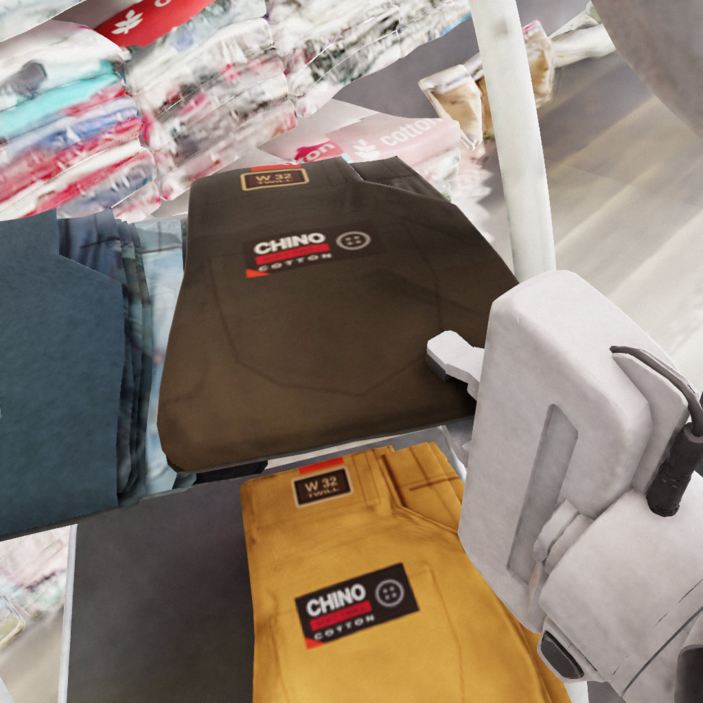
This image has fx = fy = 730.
Need depth of the point at x=429, y=612 from the camera. (Unit: m) Leave out the unit.
0.50

What distance separates the dark folded pants at x=353, y=302 from the camera, in m? Leave out the unit.
0.41

Which lies at a shorter distance from the camera: the point at x=272, y=372 or the point at x=127, y=668?
point at x=272, y=372

What's the z-distance of the point at x=28, y=395 from the camera, in m? Leave out the unit.
0.41

Would the point at x=25, y=162 be more than 1 metre from the camera in this shot?
nope

closer to camera: the point at x=500, y=701 or the point at x=86, y=646?
point at x=500, y=701

